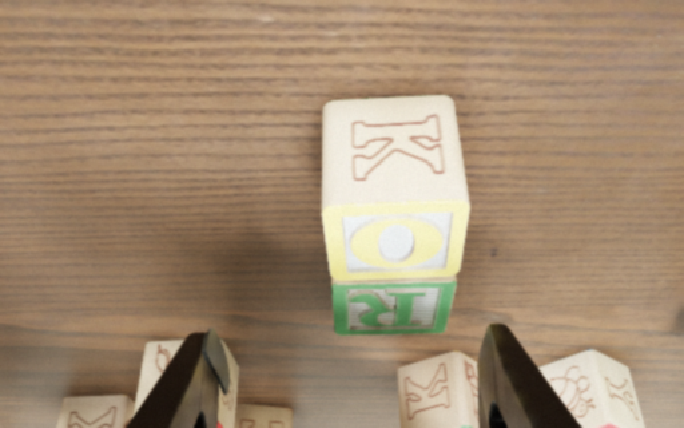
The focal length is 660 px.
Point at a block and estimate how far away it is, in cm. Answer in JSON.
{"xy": [412, 174], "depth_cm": 13.4}
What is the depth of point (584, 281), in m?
0.217
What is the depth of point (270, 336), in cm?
24.8
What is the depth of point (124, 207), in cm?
18.1
